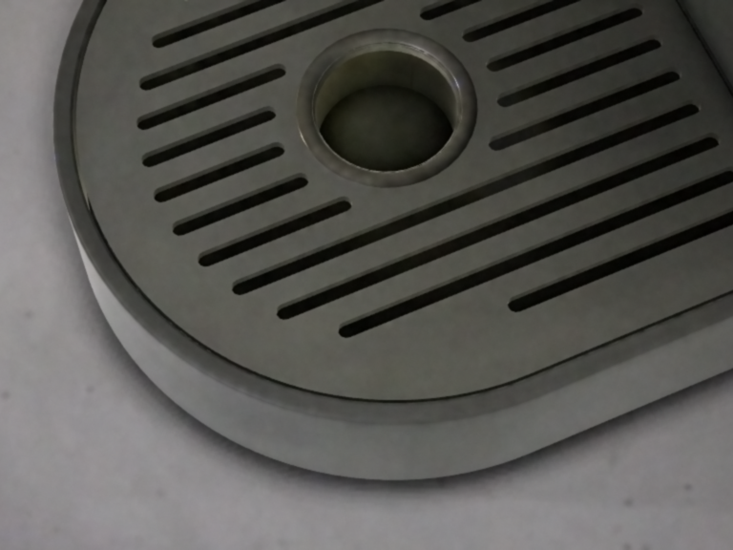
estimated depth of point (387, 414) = 30 centimeters.
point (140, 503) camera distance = 32 centimeters.
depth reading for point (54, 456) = 33 centimeters.
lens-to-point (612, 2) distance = 32 centimeters.
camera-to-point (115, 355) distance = 33 centimeters.
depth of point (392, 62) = 33 centimeters.
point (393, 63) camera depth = 33 centimeters.
